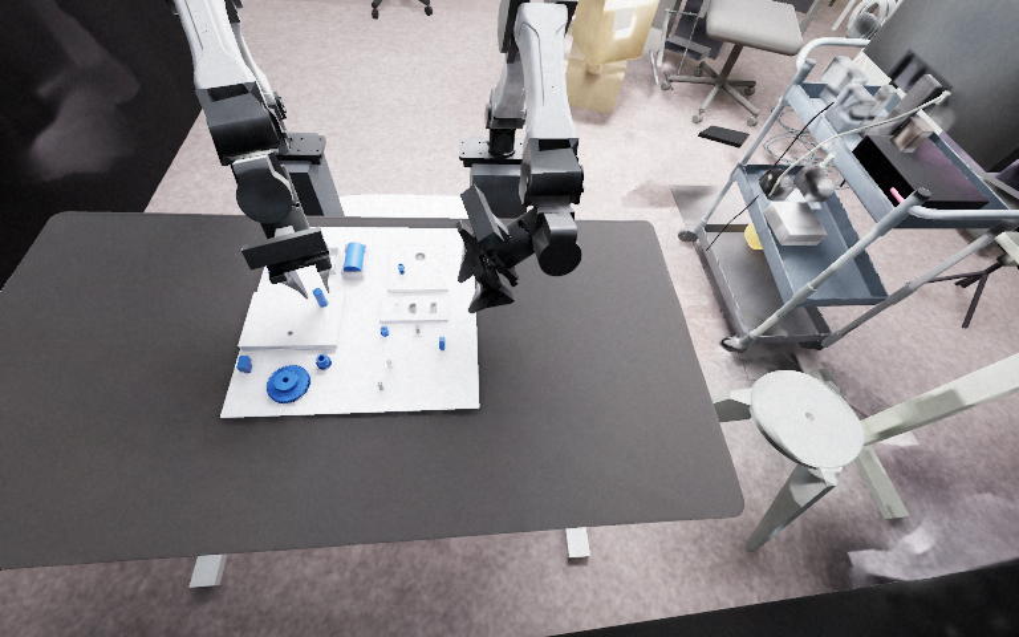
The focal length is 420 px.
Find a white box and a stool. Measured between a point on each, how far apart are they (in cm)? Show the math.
White box: at (806, 226), depth ≈ 144.4 cm
Stool: at (833, 441), depth ≈ 104.2 cm
Difference in the image plane ≈ 65.9 cm
Depth difference = 144.4 − 104.2 = 40.2 cm
Distance = √(difference in the image plane² + depth difference²) = √(65.9² + 40.2²) = 77.2 cm
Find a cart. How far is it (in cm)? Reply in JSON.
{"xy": [767, 307], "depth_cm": 172.3}
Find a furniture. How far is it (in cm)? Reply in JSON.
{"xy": [894, 421], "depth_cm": 134.6}
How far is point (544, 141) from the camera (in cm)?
54.2
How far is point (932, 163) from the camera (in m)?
1.141
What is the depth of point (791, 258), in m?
1.494
